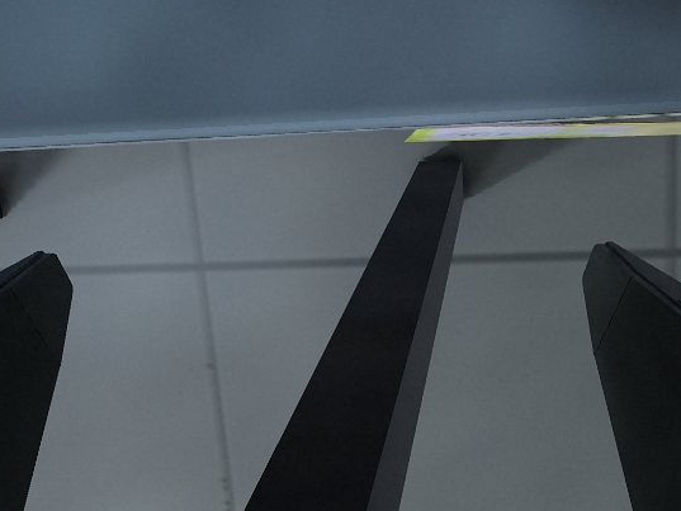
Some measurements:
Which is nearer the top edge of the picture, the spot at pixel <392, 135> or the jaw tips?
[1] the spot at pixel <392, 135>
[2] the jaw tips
[1] the spot at pixel <392, 135>
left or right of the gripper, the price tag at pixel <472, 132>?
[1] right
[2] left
[1] right
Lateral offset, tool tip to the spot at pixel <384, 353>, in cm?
right 1.7 centimeters
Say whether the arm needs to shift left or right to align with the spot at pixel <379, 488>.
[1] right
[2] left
[1] right
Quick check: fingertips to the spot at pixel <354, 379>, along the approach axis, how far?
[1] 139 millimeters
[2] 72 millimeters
[1] 139 millimeters
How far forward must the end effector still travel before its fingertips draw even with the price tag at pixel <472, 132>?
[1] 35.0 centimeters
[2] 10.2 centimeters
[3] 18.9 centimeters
[2] 10.2 centimeters
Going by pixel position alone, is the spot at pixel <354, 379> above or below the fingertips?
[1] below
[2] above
[1] below
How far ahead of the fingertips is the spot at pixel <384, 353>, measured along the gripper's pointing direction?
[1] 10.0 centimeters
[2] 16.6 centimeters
[2] 16.6 centimeters
